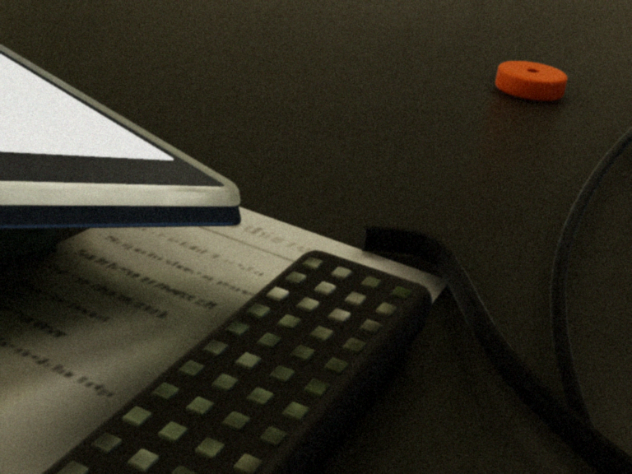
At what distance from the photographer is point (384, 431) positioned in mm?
245

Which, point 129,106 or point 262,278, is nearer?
point 262,278

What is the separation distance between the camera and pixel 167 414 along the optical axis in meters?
0.212

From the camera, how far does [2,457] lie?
0.719 ft

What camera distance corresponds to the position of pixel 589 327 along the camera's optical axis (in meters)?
0.303

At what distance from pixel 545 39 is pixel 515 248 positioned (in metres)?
0.318

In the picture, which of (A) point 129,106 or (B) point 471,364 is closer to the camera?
(B) point 471,364

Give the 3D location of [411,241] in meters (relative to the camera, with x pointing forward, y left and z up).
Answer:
(0.326, -0.032, -0.002)

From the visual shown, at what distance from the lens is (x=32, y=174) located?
236 mm

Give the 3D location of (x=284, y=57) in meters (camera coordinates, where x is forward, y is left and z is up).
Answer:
(0.529, 0.017, 0.097)

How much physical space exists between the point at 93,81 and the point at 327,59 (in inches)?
5.32

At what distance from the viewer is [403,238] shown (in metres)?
0.326

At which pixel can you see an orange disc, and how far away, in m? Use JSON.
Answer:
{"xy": [537, 88], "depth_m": 0.502}

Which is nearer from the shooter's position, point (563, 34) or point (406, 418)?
point (406, 418)

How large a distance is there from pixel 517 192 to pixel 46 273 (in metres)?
0.192

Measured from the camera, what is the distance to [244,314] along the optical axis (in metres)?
0.252

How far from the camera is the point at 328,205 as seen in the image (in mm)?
363

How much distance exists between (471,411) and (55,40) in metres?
0.342
